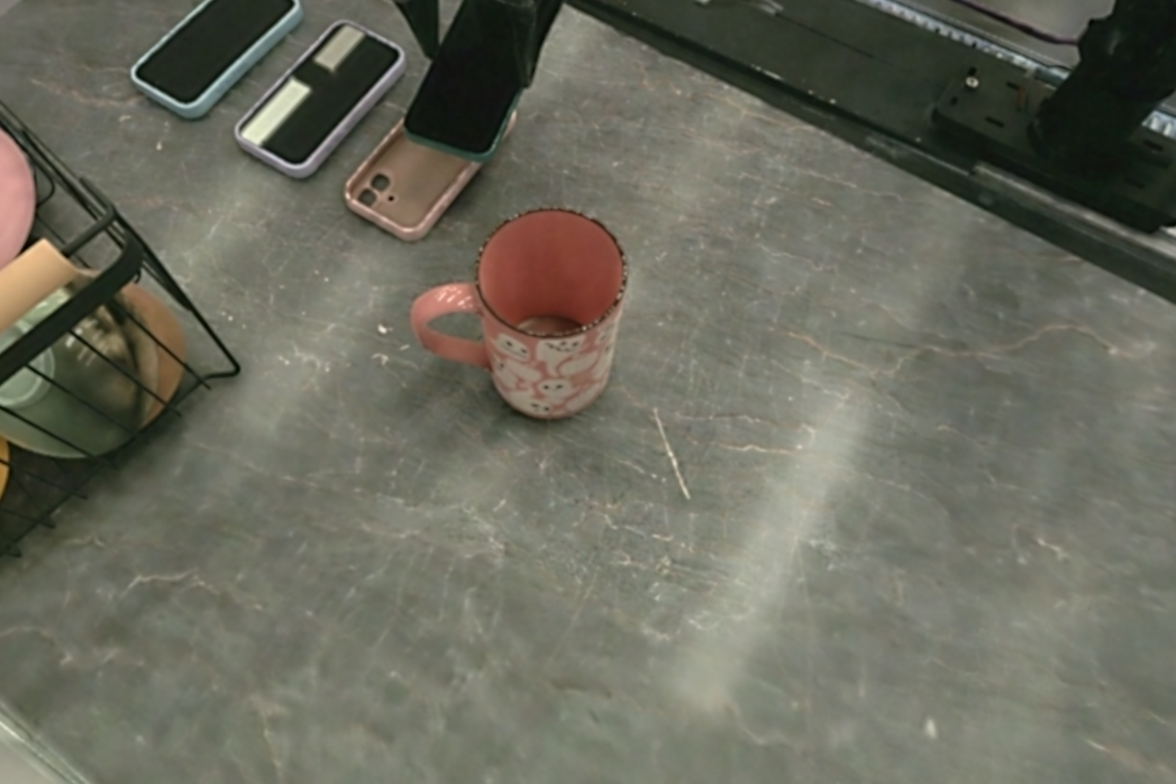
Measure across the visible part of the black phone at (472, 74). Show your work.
True size ≈ 7.3 cm
Opposite edges: (434, 55), (519, 97)
Size in the image = √((519 − 434)² + (97 − 55)²) = 95 px
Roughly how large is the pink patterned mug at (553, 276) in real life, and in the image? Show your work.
True size ≈ 11.8 cm
Opposite edges: (491, 372), (593, 217)
Size in the image = √((593 − 491)² + (372 − 217)²) = 186 px
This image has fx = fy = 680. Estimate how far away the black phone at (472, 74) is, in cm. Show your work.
Depth = focal length × true size ÷ size in the image = 680 × 7.3 ÷ 95 = 52.3 cm
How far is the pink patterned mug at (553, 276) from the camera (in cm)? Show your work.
Depth = focal length × true size ÷ size in the image = 680 × 11.8 ÷ 186 = 43.1 cm
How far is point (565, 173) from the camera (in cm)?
55.6
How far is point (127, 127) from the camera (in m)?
0.582
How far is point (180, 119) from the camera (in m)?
0.583
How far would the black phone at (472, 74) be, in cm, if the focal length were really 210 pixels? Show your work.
Depth = focal length × true size ÷ size in the image = 210 × 7.3 ÷ 95 = 16.1 cm
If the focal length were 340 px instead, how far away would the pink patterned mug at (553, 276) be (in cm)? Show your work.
Depth = focal length × true size ÷ size in the image = 340 × 11.8 ÷ 186 = 21.6 cm
